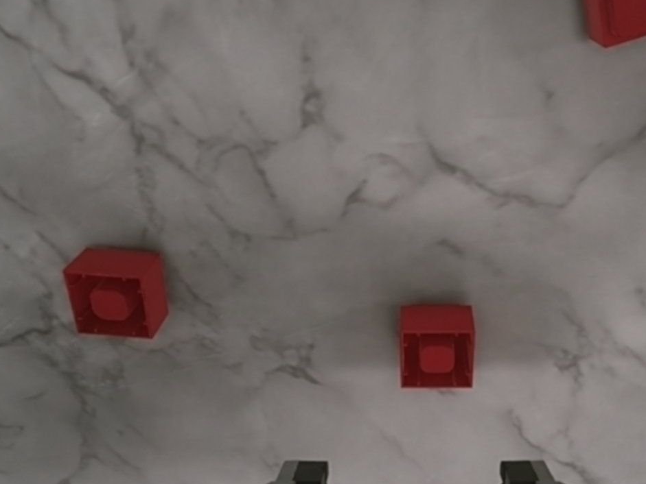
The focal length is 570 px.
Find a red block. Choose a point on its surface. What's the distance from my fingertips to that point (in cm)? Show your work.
Where the fingertips would meet: at (414, 478), depth ≈ 19.8 cm
Red block: at (108, 297), depth ≈ 23.3 cm
Ahead = object depth − fingertip depth = 23.3 − 19.8 = 3.5 cm
Right of the fingertips ≈ -12.4 cm
Down from the fingertips ≈ -6.0 cm
Total distance = √(ahead² + right² + down²) = √(3.5² + (-12.4)² + (-6.0)²) = 14.2 cm
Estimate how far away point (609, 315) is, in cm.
26.0
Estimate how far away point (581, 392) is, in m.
0.283
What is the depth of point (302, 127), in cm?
22.0
